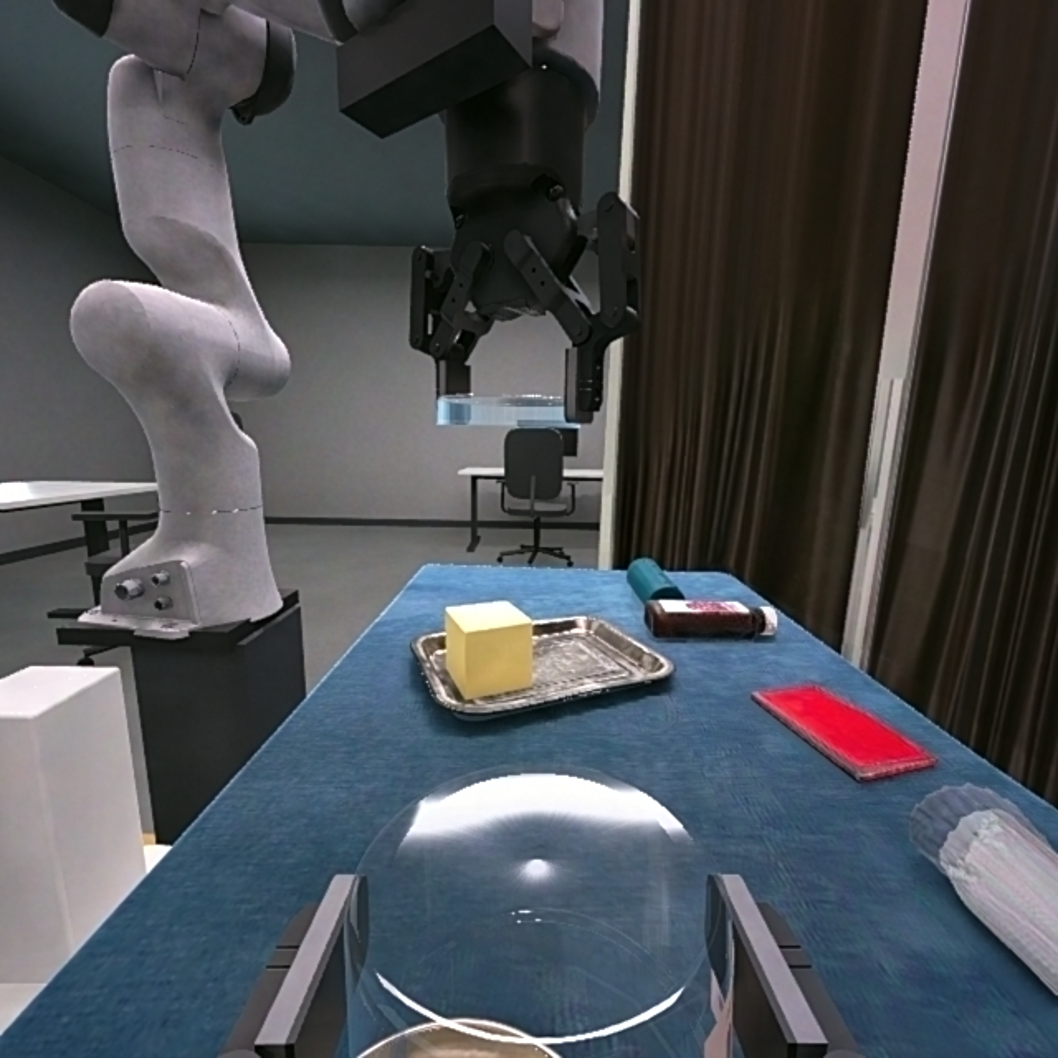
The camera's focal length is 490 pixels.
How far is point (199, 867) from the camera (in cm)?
27.9
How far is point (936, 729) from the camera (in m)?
0.43
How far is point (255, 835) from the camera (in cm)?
30.2
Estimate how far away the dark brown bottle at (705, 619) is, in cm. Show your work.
Physical size ~ 15.2 cm
Opposite edges: (643, 619), (765, 619)
Size in pixels = 765 - 643 = 122 px
Depth = focal length * physical size / size in pixels = 490 * 15.2 / 122 = 61.0 cm
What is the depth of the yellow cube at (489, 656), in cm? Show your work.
Physical size ~ 9.3 cm
Opposite edges: (487, 603), (491, 694)
Size in pixels = sqrt((491 - 487)**2 + (694 - 603)**2) = 91 px
Depth = focal length * physical size / size in pixels = 490 * 9.3 / 91 = 50.1 cm
